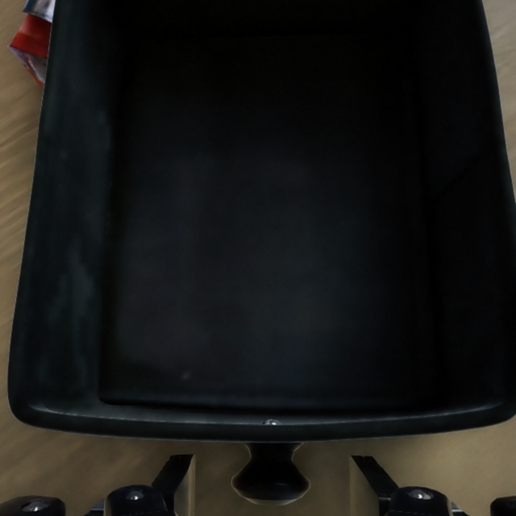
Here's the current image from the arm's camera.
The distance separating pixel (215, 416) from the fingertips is 3.7 cm.
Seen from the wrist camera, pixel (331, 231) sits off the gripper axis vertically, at 8.4 cm up.
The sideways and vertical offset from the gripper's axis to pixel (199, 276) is 2.7 cm left and 6.7 cm up.
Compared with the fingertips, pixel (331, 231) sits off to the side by 2.5 cm right.
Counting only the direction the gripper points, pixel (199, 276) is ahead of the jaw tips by 3.8 cm.
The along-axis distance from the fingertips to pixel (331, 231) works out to 3.6 cm.
